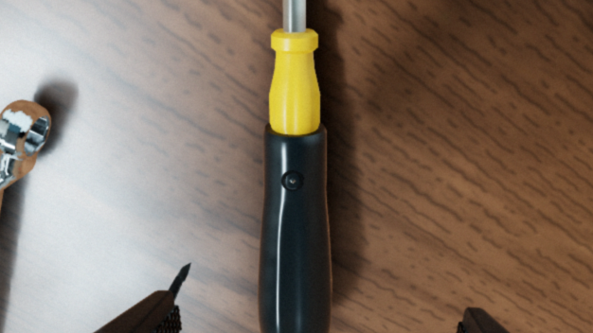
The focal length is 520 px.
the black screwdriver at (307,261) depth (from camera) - 14.3 centimetres
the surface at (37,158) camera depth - 15.7 centimetres
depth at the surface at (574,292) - 16.6 centimetres
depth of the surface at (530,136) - 14.3 centimetres
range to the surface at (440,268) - 16.5 centimetres
